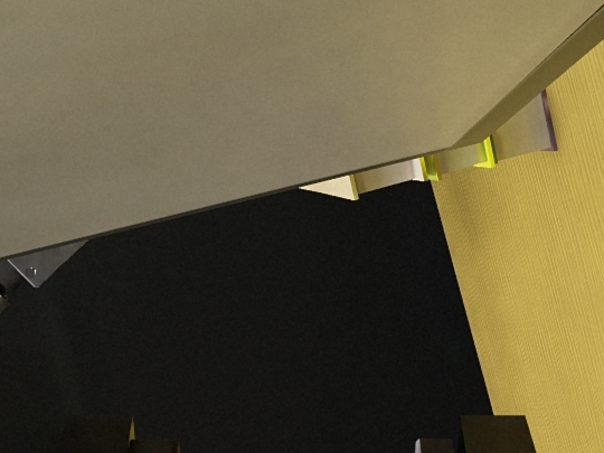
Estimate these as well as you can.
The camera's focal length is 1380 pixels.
Taking depth into account, the point at (393, 44) and the point at (338, 30) are 2.9 centimetres apart.
The photo places the point at (170, 59) at a depth of 29.5 centimetres.
Between the point at (157, 148) and the point at (326, 191), the lens is nearest to the point at (157, 148).
The z-distance from the camera to the point at (53, 57) is 27.1 centimetres.
The z-distance from the camera to the point at (338, 30) is 30.9 centimetres.
